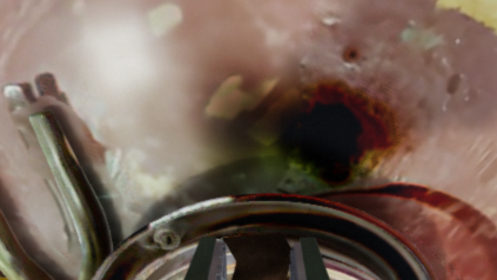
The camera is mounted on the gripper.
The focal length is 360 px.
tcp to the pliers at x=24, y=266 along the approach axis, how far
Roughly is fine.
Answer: 7cm
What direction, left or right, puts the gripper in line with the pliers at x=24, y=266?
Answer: Left
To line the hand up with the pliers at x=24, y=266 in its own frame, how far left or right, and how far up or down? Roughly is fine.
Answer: Left by 13cm, then down by 5cm
